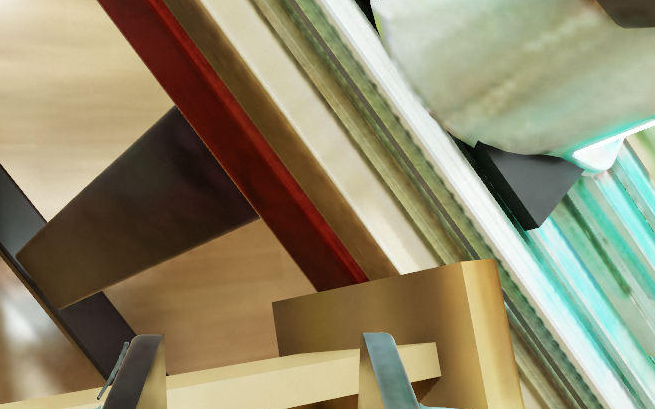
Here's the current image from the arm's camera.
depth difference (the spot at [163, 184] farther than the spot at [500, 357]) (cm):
22.3
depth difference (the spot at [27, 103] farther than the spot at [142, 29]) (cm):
68.0
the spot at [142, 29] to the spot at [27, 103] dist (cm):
76.0
